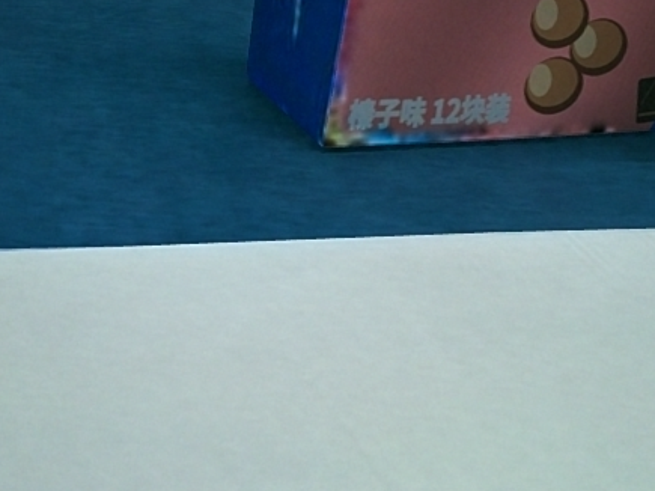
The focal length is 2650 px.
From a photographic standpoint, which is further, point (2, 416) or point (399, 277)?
point (399, 277)

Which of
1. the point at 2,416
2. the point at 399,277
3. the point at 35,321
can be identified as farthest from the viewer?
the point at 399,277

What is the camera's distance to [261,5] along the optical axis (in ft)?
2.02

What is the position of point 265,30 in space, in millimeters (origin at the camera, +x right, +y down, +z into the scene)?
(-14, -50, 613)

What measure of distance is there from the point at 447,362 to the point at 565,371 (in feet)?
0.07

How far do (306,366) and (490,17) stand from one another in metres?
0.15

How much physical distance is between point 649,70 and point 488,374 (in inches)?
6.60

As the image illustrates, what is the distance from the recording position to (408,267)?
50.9cm

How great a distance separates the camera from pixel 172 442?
0.43 meters

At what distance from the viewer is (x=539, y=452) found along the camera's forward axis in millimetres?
439

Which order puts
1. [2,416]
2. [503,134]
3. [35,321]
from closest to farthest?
[2,416] < [35,321] < [503,134]

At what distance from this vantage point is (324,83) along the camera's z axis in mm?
583

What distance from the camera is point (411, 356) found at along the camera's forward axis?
0.47 metres

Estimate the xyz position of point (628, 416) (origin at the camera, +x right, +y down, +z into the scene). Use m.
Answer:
(0.052, 0.030, 0.457)

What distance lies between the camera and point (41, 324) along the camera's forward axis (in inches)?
18.28

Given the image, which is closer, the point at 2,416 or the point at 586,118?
the point at 2,416

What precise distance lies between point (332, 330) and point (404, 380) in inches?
0.88

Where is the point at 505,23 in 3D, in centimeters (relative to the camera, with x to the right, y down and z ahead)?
(4.0, -5.0, 59.2)

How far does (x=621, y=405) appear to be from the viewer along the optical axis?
46.0 centimetres

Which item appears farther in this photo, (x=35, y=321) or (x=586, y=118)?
(x=586, y=118)

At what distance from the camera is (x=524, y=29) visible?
23.42 inches

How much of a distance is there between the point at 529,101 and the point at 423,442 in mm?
180
